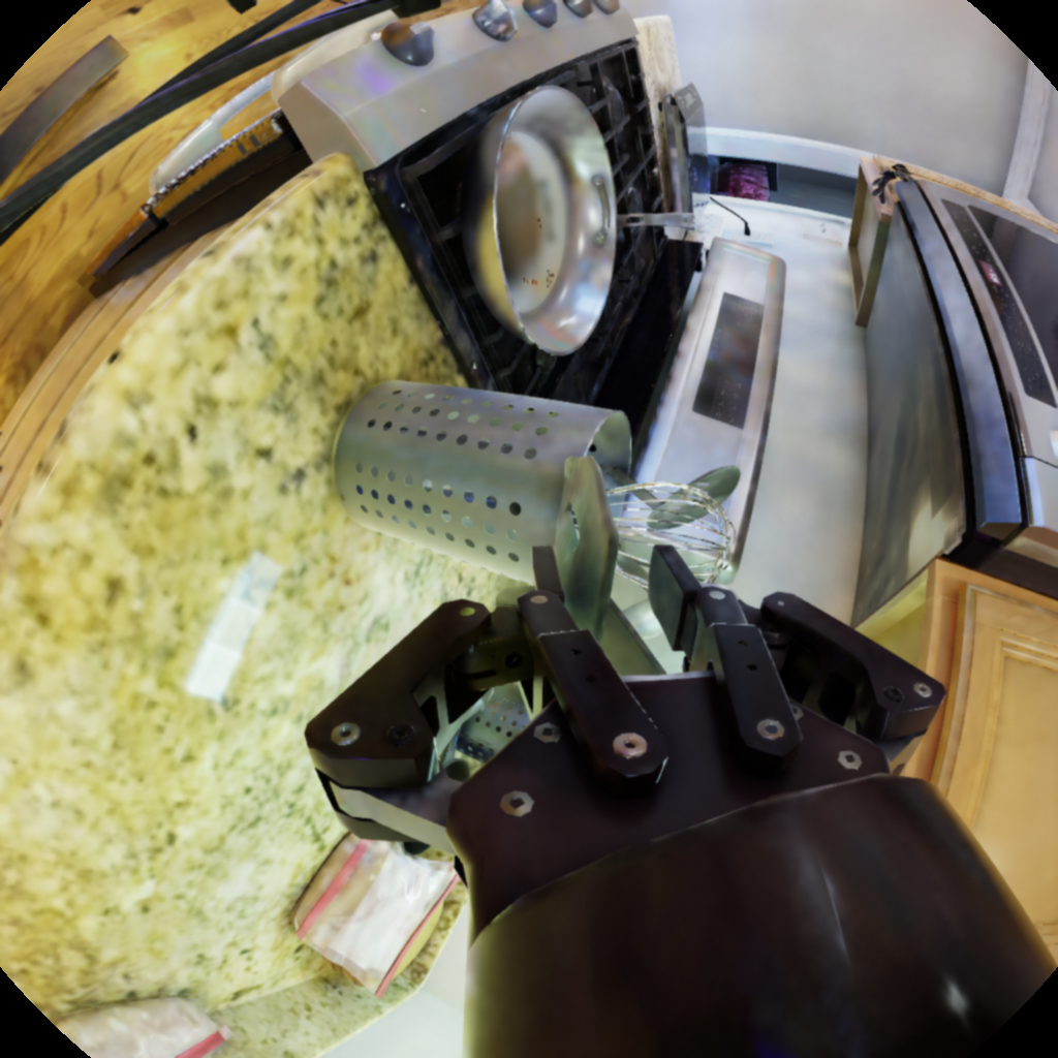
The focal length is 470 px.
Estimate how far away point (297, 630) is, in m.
0.32
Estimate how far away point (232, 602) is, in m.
0.26
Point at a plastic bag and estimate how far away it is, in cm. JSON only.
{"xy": [361, 932], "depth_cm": 35.7}
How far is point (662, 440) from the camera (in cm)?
63.2
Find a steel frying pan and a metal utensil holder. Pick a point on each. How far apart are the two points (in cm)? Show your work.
Steel frying pan: at (529, 238), depth ≈ 40.7 cm
Metal utensil holder: at (478, 534), depth ≈ 27.2 cm
Gap across the image ≈ 29.1 cm
Depth gap = 40.7 − 27.2 = 13.5 cm
Distance = √(gap across the image² + depth gap²) = √(29.1² + 13.5²) = 32.1 cm
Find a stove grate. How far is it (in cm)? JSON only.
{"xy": [493, 361], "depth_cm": 44.4}
